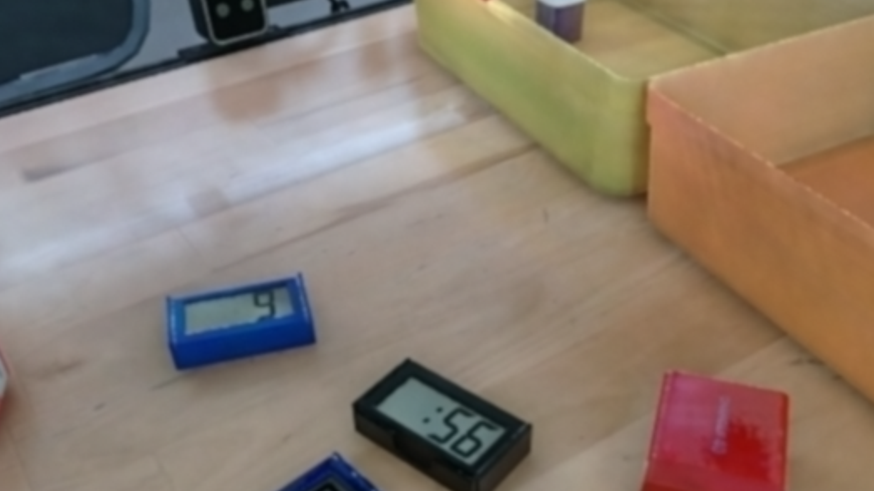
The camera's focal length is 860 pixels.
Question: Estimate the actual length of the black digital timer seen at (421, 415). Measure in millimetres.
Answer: around 63 mm

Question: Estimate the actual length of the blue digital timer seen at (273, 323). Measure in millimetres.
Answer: around 60 mm

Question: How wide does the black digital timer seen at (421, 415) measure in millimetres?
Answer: Around 36 mm, I'd say.

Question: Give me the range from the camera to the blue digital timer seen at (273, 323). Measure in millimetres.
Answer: The blue digital timer seen at (273, 323) sits about 362 mm away.

